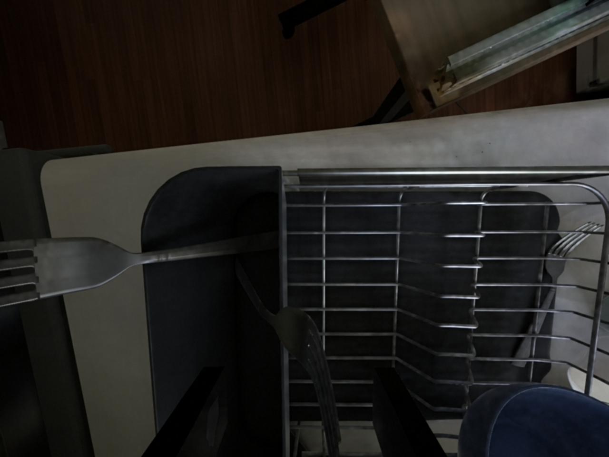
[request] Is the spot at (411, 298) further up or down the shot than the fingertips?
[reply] up
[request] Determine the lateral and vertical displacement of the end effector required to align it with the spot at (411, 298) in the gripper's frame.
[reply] 0.142 m to the right, 0.051 m down
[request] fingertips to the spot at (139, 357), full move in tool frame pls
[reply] 0.243 m to the left, 0.153 m down, 0.196 m forward
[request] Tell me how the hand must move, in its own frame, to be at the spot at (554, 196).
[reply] 0.344 m to the right, 0.084 m up, 0.193 m forward
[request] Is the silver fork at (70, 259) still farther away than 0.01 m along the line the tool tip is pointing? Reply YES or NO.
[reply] YES
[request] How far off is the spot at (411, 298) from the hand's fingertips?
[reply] 0.228 m
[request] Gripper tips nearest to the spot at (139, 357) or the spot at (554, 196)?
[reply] the spot at (139, 357)
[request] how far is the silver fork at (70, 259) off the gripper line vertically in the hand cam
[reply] 0.039 m up
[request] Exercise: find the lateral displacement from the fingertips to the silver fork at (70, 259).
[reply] 0.105 m to the left
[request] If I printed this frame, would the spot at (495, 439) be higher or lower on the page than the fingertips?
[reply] lower
